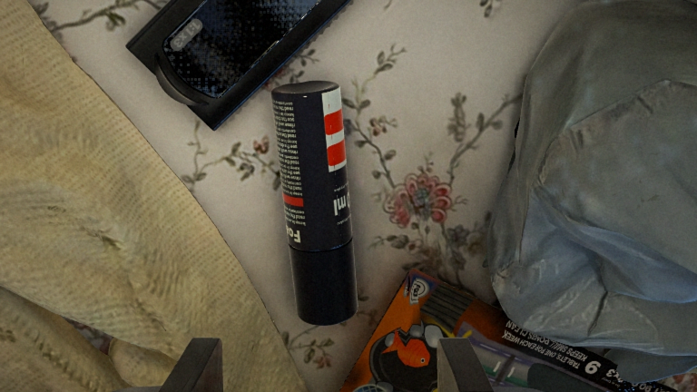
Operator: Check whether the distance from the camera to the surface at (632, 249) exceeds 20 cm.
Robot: yep
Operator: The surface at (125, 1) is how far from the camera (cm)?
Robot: 37.0
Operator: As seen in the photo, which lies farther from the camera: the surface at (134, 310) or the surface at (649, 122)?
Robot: surface at (134, 310)
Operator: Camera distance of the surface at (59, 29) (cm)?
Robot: 36.4
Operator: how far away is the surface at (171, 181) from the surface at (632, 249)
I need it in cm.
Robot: 22.6
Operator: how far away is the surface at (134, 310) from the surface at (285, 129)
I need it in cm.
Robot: 11.8
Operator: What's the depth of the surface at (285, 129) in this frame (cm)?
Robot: 37.2
